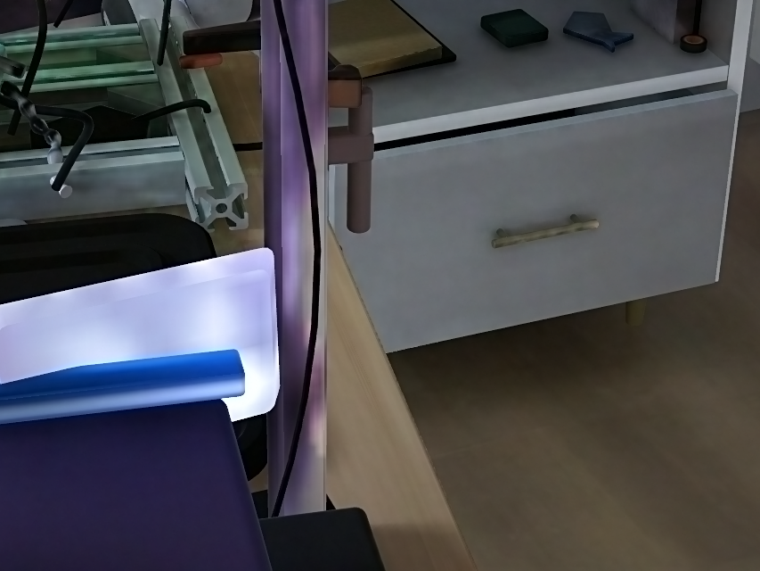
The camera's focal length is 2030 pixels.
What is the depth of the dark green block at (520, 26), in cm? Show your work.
Physical size ≈ 6.4 cm
Opposite edges: (488, 33), (539, 23)
Apparent size = sqrt((539 - 488)^2 + (33 - 23)^2) = 52 px
Depth = focal length * physical size / apparent size = 2030 * 6.4 / 52 = 249.8 cm
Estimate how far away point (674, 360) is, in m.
2.597
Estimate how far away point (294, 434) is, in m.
1.064
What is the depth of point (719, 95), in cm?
240.6
